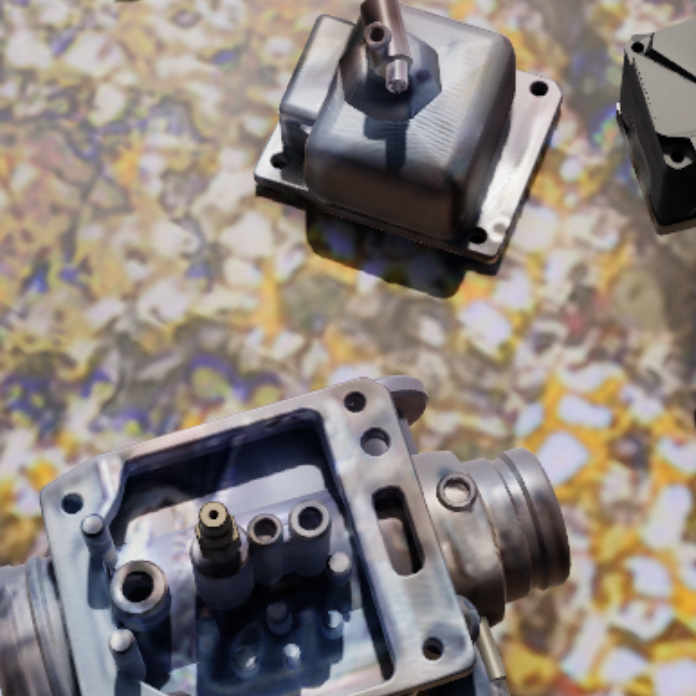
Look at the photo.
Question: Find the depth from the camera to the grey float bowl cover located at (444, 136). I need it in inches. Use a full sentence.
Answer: From the lens, the grey float bowl cover located at (444, 136) is about 14.7 inches away.

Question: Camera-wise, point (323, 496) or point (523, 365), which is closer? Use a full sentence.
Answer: The nearer to the camera, of point (323, 496) and point (523, 365), is point (323, 496).

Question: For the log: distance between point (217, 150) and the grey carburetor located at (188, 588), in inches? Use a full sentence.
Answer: Measured point to point, point (217, 150) and the grey carburetor located at (188, 588) are 6.3 inches apart.

